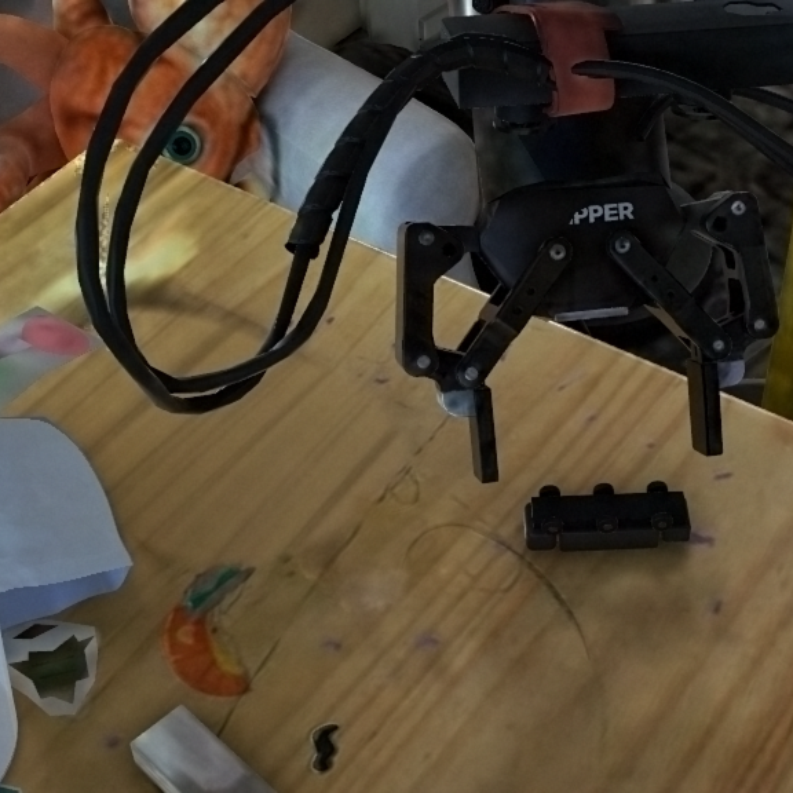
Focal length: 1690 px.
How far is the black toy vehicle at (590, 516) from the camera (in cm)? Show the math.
Physical size ≈ 6.9 cm
Edges: (524, 519), (688, 513)
Size in pixels = √((688 − 524)² + (519 − 513)²) = 164 px
Distance = focal length × physical size / size in pixels = 1690 × 6.9 / 164 = 71.1 cm
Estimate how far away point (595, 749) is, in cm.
64.7
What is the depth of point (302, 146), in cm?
155.7
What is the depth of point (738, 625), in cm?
69.0
